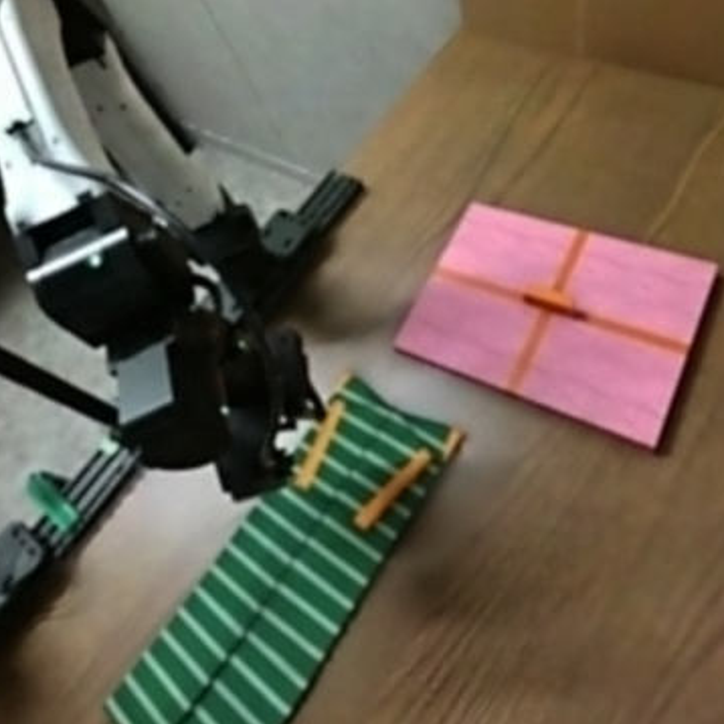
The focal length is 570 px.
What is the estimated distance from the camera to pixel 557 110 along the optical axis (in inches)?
31.19

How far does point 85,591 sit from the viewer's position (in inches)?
27.66

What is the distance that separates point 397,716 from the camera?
55.0cm

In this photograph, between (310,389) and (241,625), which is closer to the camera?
(310,389)

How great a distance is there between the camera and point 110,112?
510 millimetres

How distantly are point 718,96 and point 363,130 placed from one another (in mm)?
888

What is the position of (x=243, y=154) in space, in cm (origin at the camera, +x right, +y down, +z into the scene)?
(-40.6, -75.4, 203.9)

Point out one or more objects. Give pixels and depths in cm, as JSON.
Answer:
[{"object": "lid", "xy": [599, 367], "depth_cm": 59.9}]

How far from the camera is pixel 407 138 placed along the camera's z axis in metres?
0.856

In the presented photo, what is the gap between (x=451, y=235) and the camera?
755mm

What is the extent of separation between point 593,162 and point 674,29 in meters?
0.202

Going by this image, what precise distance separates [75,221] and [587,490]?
19.90 inches

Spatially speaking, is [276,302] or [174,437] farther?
[276,302]

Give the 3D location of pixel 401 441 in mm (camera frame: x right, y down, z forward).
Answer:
(49, 84, 643)

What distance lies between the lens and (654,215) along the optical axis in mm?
675

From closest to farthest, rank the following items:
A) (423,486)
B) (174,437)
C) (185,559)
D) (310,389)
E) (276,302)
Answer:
(174,437) → (310,389) → (423,486) → (185,559) → (276,302)

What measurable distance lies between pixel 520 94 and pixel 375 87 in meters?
0.514

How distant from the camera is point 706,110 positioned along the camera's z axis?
0.715m
